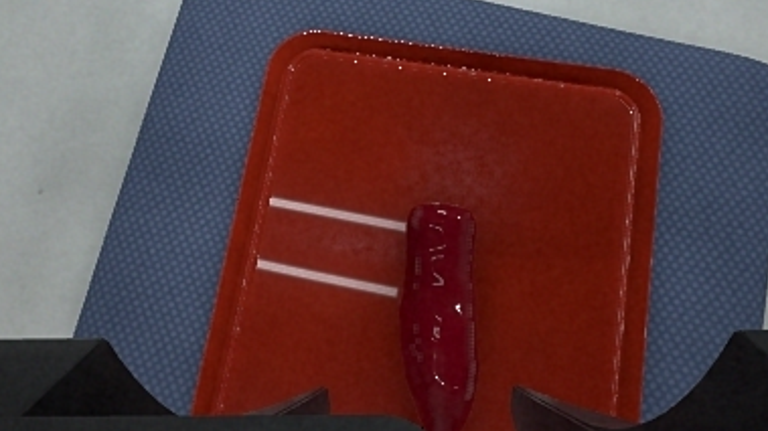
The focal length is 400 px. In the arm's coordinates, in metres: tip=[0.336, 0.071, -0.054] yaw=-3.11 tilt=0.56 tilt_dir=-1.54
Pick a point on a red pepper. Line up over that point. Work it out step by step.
Red pepper: at (446, 405)
Spot straight below the gripper: (419, 363)
Error right in the picture ≈ 0.012 m
Error up in the picture ≈ -0.019 m
Picture right, in the arm's axes = (cos(yaw), sin(yaw)) = (cos(-3.11), sin(-3.11)) = (-1.000, -0.032)
Picture up, in the arm's axes = (-sin(yaw), cos(yaw)) = (0.032, -1.000)
Move = error right × picture right + error up × picture up = 0.012 × (-1.000, -0.032) + (-0.019) × (0.032, -1.000) = (-0.013, 0.019) m
Goal = tip + move = (0.336, 0.071) + (-0.013, 0.019) = (0.323, 0.090) m
Distance to move = √((-0.013)² + 0.019²) = 0.023 m
Lined up to begin with (within 0.02 m)? 0.023 ≥ 0.02, so no
